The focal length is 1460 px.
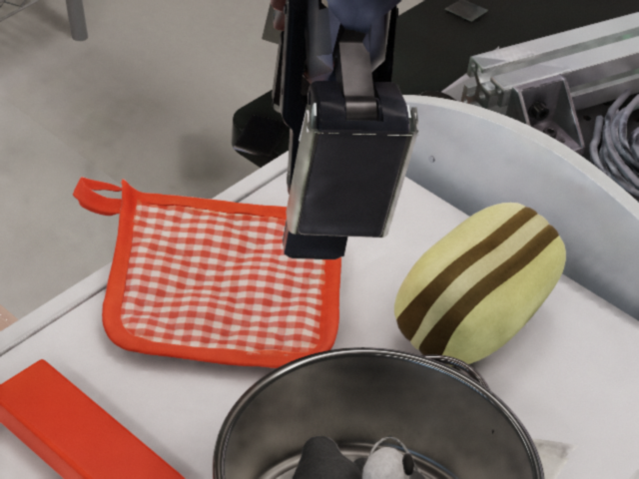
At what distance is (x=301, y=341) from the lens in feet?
2.128

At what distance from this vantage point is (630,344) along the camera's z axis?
678mm

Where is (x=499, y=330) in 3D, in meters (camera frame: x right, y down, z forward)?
(0.078, 0.039, 0.630)

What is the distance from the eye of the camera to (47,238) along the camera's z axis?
6.193ft

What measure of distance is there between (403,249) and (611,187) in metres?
0.104

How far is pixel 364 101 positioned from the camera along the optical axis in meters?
0.427

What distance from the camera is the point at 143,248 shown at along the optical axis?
2.234 feet

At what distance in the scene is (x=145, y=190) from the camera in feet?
6.484

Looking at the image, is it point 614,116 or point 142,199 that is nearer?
point 142,199

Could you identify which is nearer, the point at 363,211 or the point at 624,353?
the point at 363,211

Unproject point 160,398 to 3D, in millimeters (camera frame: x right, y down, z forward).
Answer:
(-68, 68, 626)

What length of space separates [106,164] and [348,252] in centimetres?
134.3

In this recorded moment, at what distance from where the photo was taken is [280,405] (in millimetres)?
581

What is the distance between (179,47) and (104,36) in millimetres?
116

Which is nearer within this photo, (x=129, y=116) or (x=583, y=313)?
(x=583, y=313)

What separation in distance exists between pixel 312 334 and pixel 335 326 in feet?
0.038

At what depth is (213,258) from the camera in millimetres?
685
